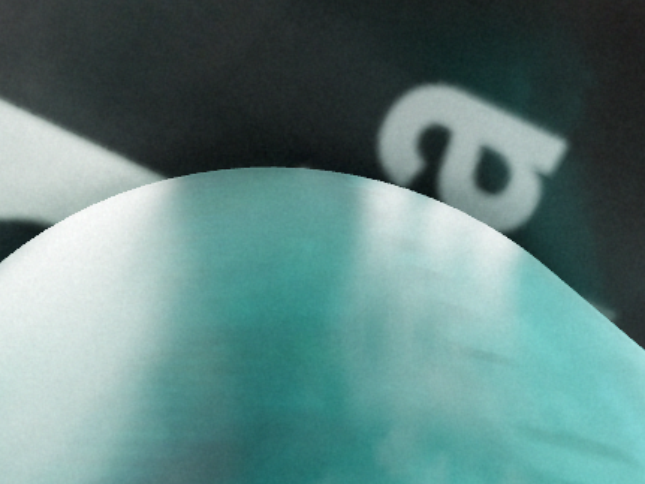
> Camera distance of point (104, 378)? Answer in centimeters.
10.8 centimeters
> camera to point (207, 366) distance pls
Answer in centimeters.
10.8 centimeters
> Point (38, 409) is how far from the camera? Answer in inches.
4.1 inches
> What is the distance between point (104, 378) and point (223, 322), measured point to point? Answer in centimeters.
1.6 centimeters
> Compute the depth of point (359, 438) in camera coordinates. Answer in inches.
3.6 inches
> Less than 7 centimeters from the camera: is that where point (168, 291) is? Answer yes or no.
no
